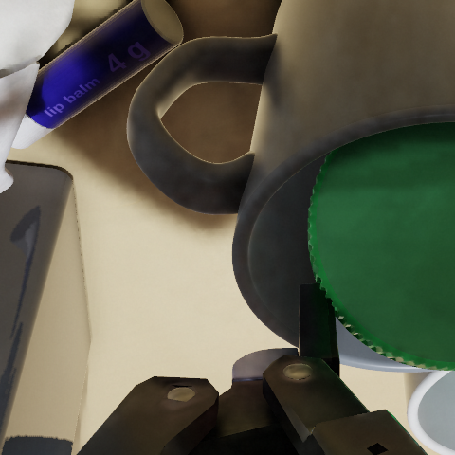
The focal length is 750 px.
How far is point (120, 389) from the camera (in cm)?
37.1
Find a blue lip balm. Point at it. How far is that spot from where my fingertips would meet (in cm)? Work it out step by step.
Where the fingertips would meet: at (439, 316), depth ≈ 17.3 cm
Blue lip balm: at (76, 68), depth ≈ 21.5 cm
Forward = object depth - fingertip depth = 21.5 - 17.3 = 4.2 cm
Right of the fingertips ≈ -9.8 cm
Down from the fingertips ≈ -6.6 cm
Total distance = √(forward² + right² + down²) = √(4.2² + (-9.8)² + (-6.6)²) = 12.5 cm
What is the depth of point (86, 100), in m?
0.223
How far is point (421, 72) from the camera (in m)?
0.146
